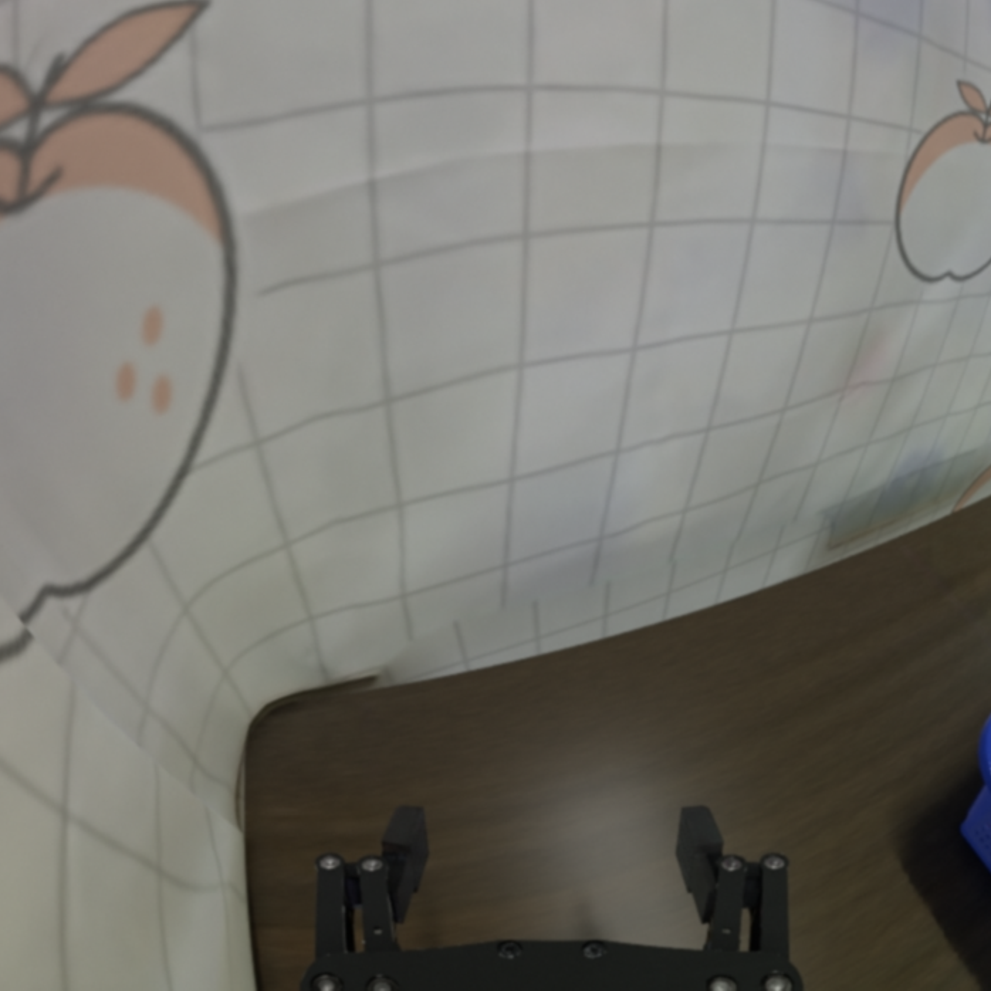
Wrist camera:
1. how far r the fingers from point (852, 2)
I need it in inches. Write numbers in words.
Seventeen inches.
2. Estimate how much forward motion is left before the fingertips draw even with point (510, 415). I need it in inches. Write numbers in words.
Seven inches.
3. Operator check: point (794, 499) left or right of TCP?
Right.
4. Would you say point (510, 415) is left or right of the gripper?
Left.
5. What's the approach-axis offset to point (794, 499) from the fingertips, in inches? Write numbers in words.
Thirteen inches.
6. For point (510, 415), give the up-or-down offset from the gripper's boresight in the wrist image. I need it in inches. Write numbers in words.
Up five inches.
